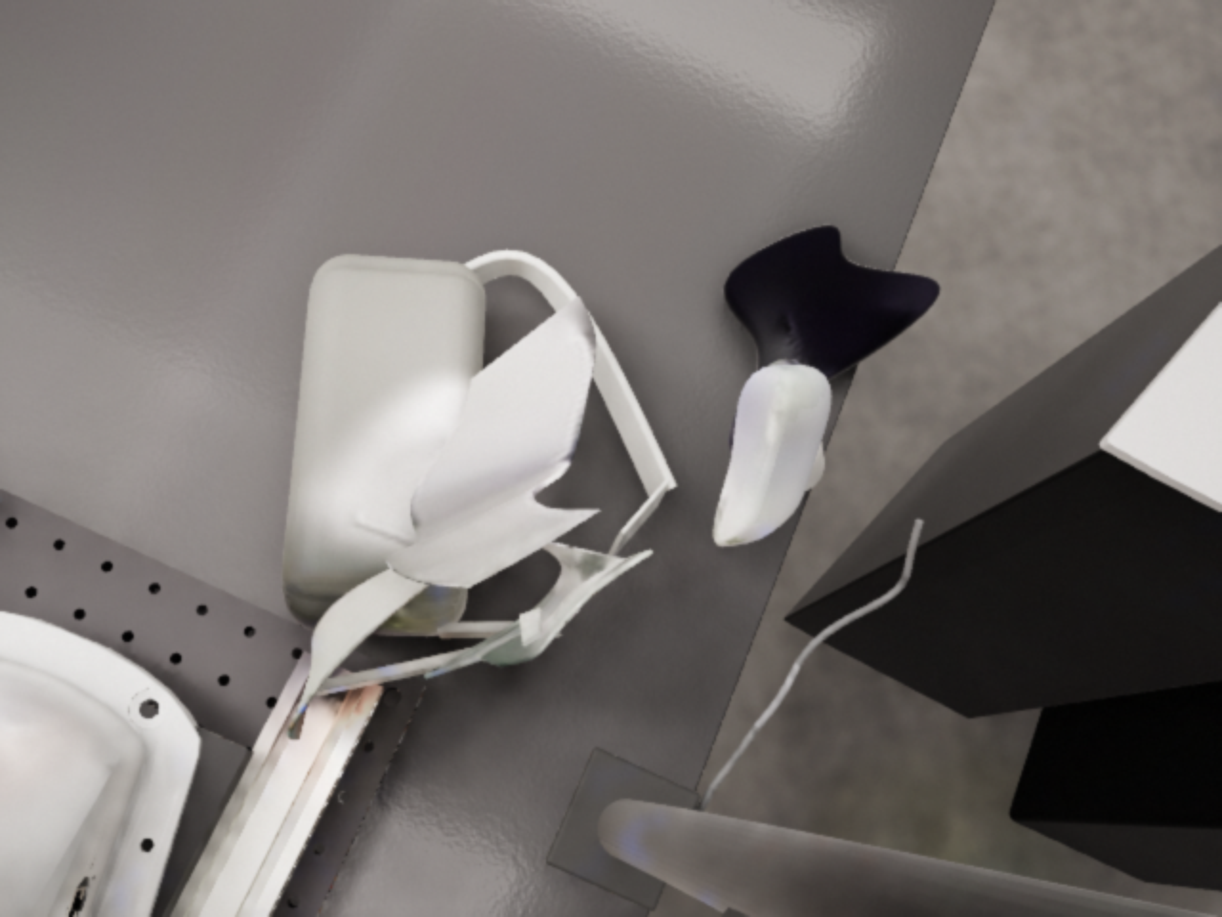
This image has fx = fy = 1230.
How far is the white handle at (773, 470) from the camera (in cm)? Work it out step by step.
Physical size ≈ 8.3 cm
Edges: (762, 536), (792, 359)
Size in the image = √((792 − 762)² + (536 − 359)²) = 180 px
Depth = focal length × physical size ÷ size in the image = 1230 × 8.3 ÷ 180 = 56.7 cm
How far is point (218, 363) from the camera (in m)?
0.636
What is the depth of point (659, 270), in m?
0.683
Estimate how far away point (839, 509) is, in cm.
147.5
